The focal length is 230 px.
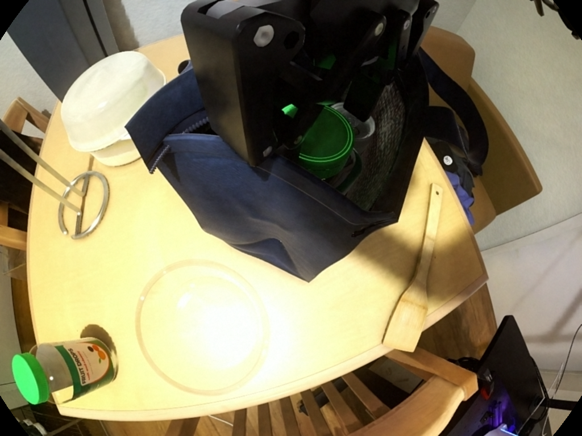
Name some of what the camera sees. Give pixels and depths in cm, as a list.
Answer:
- clear bowl (212, 347): 26.4 cm
- metal paper towel holder (54, 172): 22.5 cm
- jar (81, 363): 16.6 cm
- wooden chair (424, 403): 20.7 cm

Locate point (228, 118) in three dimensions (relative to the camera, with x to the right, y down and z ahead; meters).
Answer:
(-0.020, -0.032, 0.068)

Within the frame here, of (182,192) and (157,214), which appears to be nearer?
(182,192)

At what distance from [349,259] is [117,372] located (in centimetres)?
40.0

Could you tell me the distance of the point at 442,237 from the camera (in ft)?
1.174

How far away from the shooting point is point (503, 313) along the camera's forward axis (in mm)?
1000

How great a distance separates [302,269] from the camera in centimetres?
25.8

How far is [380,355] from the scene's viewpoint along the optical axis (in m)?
0.291

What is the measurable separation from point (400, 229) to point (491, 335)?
1572mm

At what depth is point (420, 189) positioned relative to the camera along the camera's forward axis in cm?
38.4

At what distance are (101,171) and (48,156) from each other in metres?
0.227

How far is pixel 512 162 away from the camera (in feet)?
2.203

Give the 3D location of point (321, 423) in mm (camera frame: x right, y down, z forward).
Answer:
(49, 326, 270)

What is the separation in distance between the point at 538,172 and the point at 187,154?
124.0cm

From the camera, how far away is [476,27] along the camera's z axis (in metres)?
0.589

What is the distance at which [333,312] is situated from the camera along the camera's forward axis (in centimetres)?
30.2

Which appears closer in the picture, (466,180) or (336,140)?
(336,140)

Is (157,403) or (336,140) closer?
(336,140)
